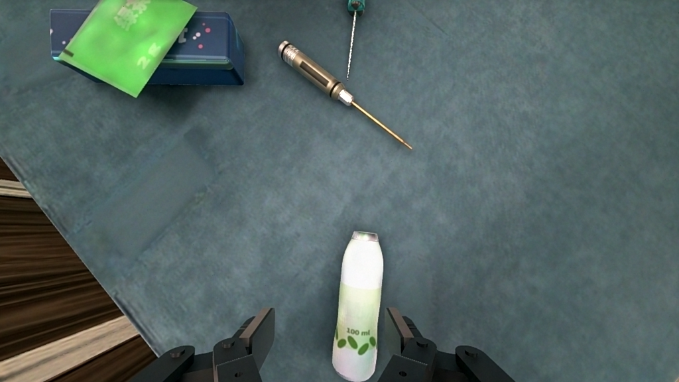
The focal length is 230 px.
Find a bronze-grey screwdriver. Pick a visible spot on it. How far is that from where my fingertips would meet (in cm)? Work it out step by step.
Where the fingertips would meet: at (329, 322), depth ≈ 14.5 cm
Bronze-grey screwdriver: at (286, 48), depth ≈ 23.1 cm
Ahead = object depth − fingertip depth = 23.1 − 14.5 = 8.6 cm
Right of the fingertips ≈ -4.8 cm
Down from the fingertips ≈ -22.9 cm
Distance = √(ahead² + right² + down²) = √(8.6² + (-4.8)² + (-22.9)²) = 24.9 cm
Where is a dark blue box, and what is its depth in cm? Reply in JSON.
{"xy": [210, 78], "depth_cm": 23.0}
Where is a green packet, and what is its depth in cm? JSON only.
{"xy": [136, 26], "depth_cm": 19.9}
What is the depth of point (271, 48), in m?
0.25
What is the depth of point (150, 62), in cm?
19.5
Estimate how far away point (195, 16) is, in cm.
20.9
